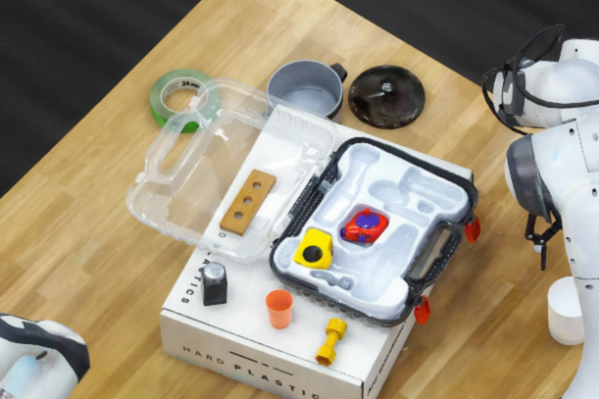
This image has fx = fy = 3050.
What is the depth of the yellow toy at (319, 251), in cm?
466.5
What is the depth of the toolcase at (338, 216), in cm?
478.6
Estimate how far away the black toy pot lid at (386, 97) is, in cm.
483.2
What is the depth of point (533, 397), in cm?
450.7
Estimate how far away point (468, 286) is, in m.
4.625
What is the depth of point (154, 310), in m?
4.601
